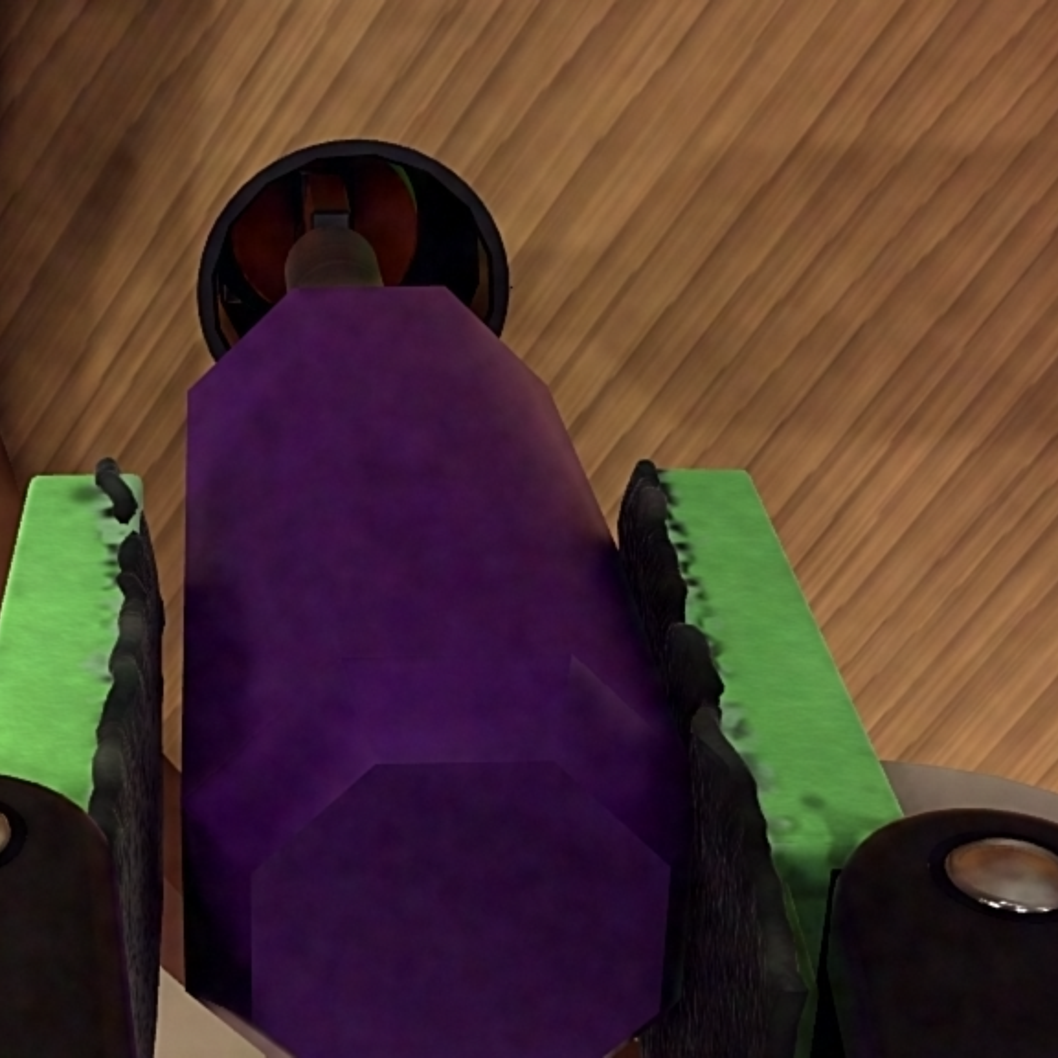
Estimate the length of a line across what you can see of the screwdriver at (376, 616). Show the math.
Physical size: about 2.3 cm
Edge pixels: (184, 616), (640, 616)
Size in pixels = 640 - 184 = 456 px
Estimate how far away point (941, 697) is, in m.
0.200
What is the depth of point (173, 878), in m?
0.185
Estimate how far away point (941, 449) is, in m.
0.190
